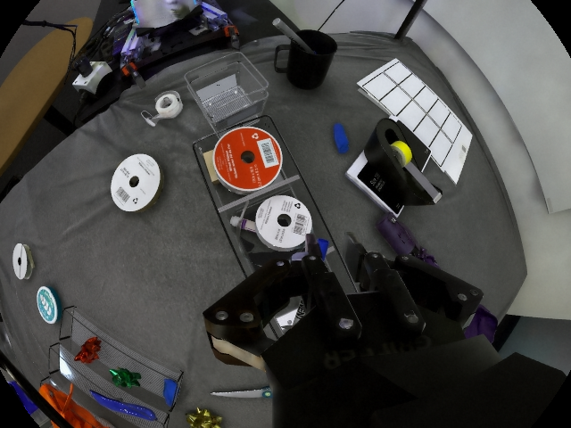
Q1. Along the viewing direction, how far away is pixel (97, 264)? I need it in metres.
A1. 0.293

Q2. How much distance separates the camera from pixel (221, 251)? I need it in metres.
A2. 0.327

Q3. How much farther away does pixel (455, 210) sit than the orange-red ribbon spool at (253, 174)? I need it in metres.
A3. 0.095

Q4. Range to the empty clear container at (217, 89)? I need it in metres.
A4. 0.338

